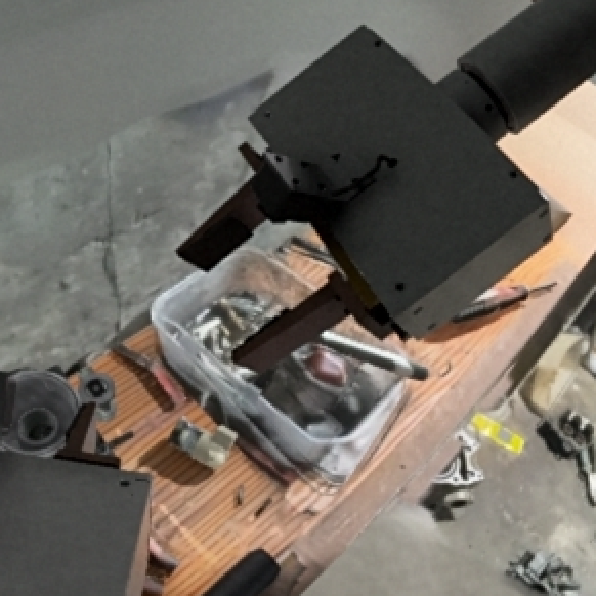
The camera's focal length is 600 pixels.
Prompt: Point (343, 199) is it farther from camera than point (355, 355)? (yes/no)
Response: No

Prompt: Give me the depth of point (334, 246). Measure in centimetres.
Response: 27.2 cm

Prompt: How far back from the lens is point (261, 275), in centimetres?
Response: 53.0 cm

Prompt: Depth to point (355, 183), please. Measure in centimetres.
Response: 26.4 cm

